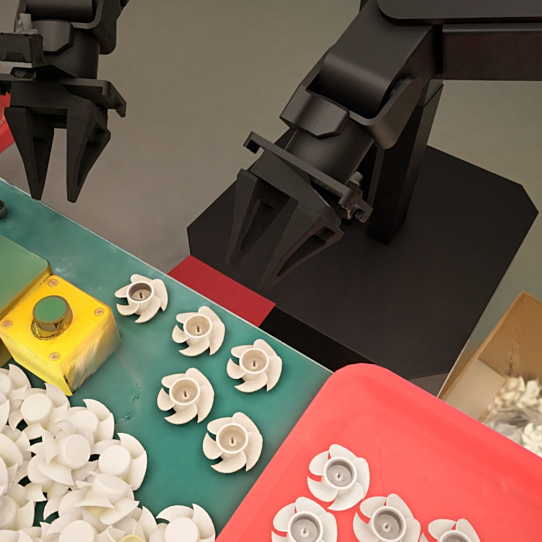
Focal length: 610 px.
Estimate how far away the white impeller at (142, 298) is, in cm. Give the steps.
Real size ≈ 4.6 cm
Endpoints: (126, 315), (161, 280)
Apparent size = √((161 - 126)² + (315 - 280)²) = 49 px
Depth = focal length × real size / apparent size = 610 × 4.6 / 49 = 57.3 cm
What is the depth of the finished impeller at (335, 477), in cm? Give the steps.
Real size ≈ 4.7 cm
Endpoints: (310, 463), (365, 495)
Apparent size = √((365 - 310)² + (495 - 463)²) = 64 px
Depth = focal length × real size / apparent size = 610 × 4.7 / 64 = 44.8 cm
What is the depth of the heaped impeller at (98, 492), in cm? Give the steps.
Real size ≈ 4.4 cm
Endpoints: (77, 480), (132, 513)
Apparent size = √((132 - 77)² + (513 - 480)²) = 64 px
Depth = focal length × real size / apparent size = 610 × 4.4 / 64 = 41.9 cm
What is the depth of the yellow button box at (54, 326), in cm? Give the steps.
Real size ≈ 8.4 cm
Endpoints: (25, 299), (98, 367)
Apparent size = √((98 - 25)² + (367 - 299)²) = 100 px
Depth = focal length × real size / apparent size = 610 × 8.4 / 100 = 51.2 cm
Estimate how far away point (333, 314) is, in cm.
117.6
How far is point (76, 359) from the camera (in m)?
0.493
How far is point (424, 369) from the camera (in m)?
1.107
